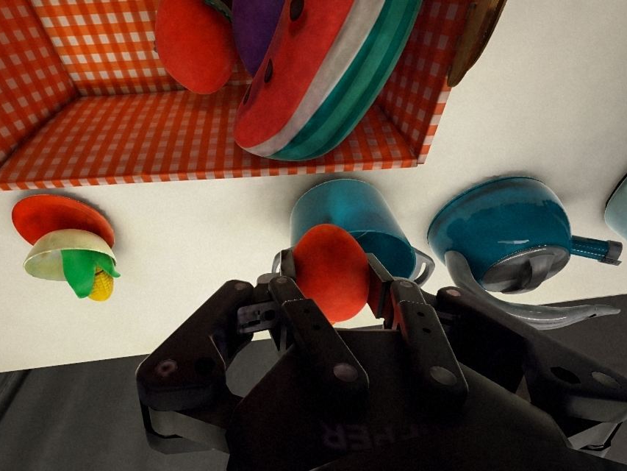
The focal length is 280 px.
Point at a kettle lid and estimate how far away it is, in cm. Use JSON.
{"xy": [525, 273], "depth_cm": 26.7}
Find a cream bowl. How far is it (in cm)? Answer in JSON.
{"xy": [50, 247], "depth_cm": 26.6}
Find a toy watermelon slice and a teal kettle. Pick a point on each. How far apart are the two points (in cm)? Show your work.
Toy watermelon slice: at (345, 45), depth ≈ 9.8 cm
Teal kettle: at (469, 246), depth ≈ 27.8 cm
Offset in the image plane ≈ 18.7 cm
Depth offset = 27.8 - 9.8 = 18.0 cm
Distance = sqrt(offset in the image plane^2 + depth offset^2) = sqrt(18.7^2 + 18.0^2) = 26.0 cm
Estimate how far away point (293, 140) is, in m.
0.12
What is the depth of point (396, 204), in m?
0.30
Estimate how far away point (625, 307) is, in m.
0.77
